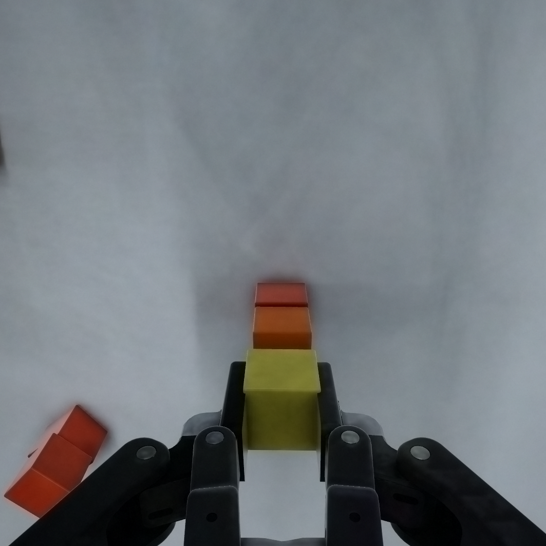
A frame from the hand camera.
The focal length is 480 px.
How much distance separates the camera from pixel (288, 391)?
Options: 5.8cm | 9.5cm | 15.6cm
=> 15.6cm
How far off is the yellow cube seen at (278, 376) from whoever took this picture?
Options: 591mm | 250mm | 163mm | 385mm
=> 163mm
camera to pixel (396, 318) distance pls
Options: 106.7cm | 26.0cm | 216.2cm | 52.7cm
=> 26.0cm
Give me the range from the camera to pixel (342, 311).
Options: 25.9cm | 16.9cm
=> 25.9cm
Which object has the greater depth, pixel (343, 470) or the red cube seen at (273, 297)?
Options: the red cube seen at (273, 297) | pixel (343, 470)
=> the red cube seen at (273, 297)
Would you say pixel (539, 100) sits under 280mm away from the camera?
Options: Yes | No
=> Yes
